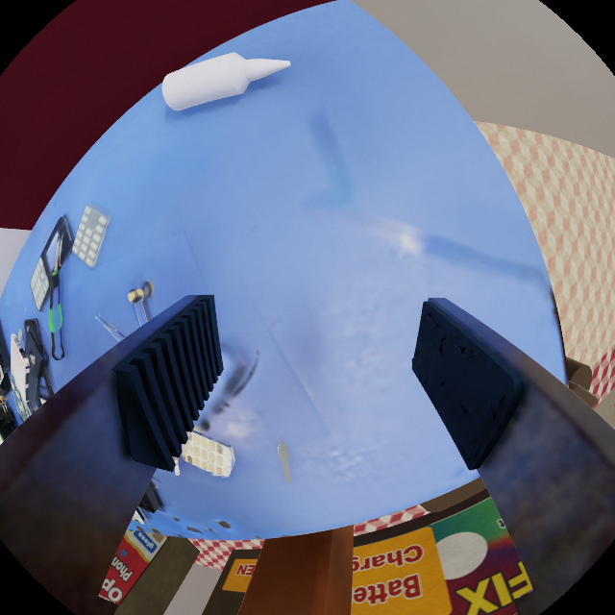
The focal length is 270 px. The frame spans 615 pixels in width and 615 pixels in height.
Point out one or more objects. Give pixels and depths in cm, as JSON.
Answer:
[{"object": "white glue bottle", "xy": [231, 70], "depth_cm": 11.8}, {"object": "green handled screwdriver", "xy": [55, 315], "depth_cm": 18.1}, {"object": "cream keypad", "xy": [218, 455], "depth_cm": 17.6}, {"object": "grey keypad", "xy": [94, 220], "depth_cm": 17.3}, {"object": "black phone", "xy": [39, 279], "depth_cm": 19.1}]

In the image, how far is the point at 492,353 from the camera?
40mm

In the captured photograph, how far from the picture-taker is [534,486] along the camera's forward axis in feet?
0.074

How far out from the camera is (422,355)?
0.224 ft

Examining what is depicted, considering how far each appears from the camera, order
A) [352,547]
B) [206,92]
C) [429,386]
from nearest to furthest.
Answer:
[429,386] → [206,92] → [352,547]

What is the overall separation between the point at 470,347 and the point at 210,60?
21.3 centimetres

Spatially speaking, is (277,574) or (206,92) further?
(277,574)

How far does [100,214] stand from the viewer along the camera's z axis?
6.77 inches

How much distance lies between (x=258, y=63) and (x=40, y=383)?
42.3 centimetres

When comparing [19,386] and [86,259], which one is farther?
[19,386]

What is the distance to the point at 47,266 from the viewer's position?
18.7cm

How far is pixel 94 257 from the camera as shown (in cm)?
17.7

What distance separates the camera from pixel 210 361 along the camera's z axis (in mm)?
68

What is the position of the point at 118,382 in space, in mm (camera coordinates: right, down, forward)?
(-29, 12, 33)

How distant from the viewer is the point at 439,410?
55 mm

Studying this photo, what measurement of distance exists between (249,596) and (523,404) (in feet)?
1.624

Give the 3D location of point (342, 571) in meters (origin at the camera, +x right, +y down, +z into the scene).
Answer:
(0.061, 0.460, 0.296)
